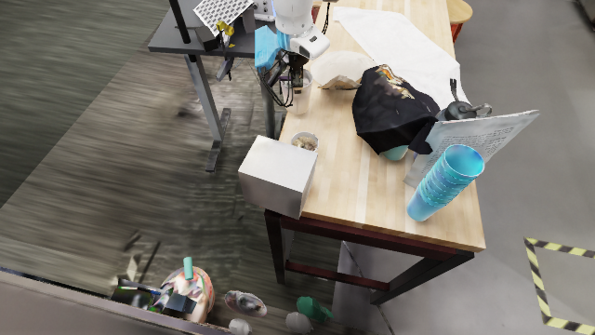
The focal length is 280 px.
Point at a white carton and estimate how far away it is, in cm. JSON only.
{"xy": [282, 166], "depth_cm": 65.8}
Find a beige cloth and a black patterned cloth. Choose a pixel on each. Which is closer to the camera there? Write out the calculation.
Beige cloth: at (330, 68), depth ≈ 99.8 cm
Black patterned cloth: at (367, 100), depth ≈ 89.7 cm
Comparison: 89.7 < 99.8
Answer: black patterned cloth
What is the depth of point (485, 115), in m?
0.691
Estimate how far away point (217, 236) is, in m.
1.755
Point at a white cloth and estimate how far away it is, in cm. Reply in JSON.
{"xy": [428, 71], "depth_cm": 105.1}
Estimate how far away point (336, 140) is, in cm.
89.6
